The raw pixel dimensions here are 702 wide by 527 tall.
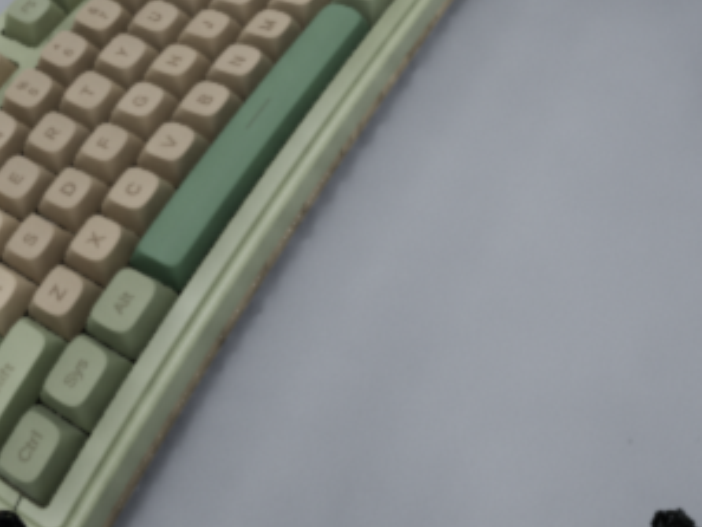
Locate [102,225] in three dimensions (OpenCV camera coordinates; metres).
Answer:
(-0.072, -0.012, 0.199)

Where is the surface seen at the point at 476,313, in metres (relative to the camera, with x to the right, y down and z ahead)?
(0.039, 0.015, 0.220)

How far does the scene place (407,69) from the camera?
265 millimetres

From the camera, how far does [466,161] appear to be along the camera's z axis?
0.25 meters

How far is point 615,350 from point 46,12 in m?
0.23

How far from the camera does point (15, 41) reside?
0.24m

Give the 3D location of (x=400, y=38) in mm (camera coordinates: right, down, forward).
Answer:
(17, -80, 247)

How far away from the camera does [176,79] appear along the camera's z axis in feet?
0.74

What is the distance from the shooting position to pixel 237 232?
0.21 m

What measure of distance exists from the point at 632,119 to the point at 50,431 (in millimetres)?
226

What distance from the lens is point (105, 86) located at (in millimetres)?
223

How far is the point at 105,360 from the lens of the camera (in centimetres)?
18.1

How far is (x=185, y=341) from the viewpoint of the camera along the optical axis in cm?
19.5

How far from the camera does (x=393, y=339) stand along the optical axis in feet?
0.71
